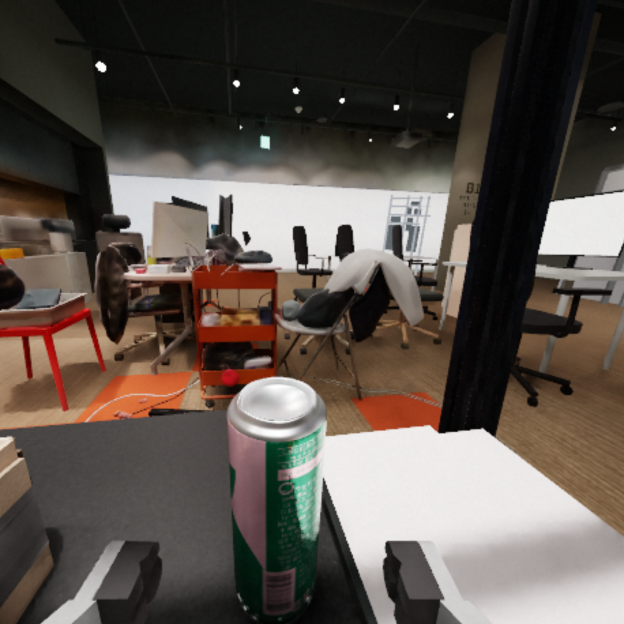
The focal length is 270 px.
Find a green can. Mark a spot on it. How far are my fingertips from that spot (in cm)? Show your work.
Where the fingertips would meet: pixel (272, 549), depth ≈ 9.4 cm
Green can: pixel (258, 444), depth ≈ 12.3 cm
Forward = object depth − fingertip depth = 12.3 − 9.4 = 2.9 cm
Right of the fingertips ≈ -0.8 cm
Down from the fingertips ≈ -2.3 cm
Distance = √(forward² + right² + down²) = √(2.9² + (-0.8)² + (-2.3)²) = 3.8 cm
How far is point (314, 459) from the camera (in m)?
0.133
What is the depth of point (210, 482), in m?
0.249
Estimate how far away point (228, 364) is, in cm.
152.3
